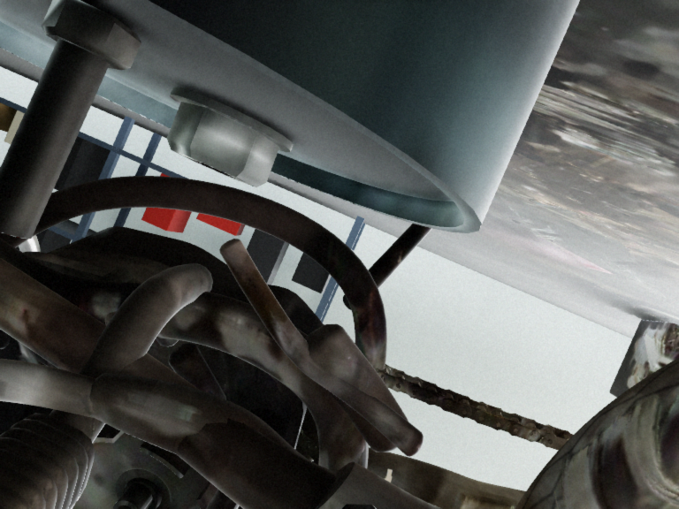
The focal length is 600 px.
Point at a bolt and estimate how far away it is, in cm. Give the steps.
Position in the image: (39, 159)
Opposite edges: (3, 233), (101, 10)
Apparent size = √((101 − 3)² + (233 − 10)²) = 244 px
Physical size ≈ 2.4 cm
Distance = focal length × physical size / apparent size = 600 × 2.4 / 244 = 5.9 cm
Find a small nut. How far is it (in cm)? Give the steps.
Position in the image: (209, 118)
Opposite edges: (175, 117), (273, 162)
Apparent size = √((273 − 175)² + (162 − 117)²) = 108 px
Physical size ≈ 1.6 cm
Distance = focal length × physical size / apparent size = 600 × 1.6 / 108 = 8.9 cm
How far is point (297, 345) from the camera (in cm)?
29.0
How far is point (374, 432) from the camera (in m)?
0.30
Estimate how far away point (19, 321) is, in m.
0.26
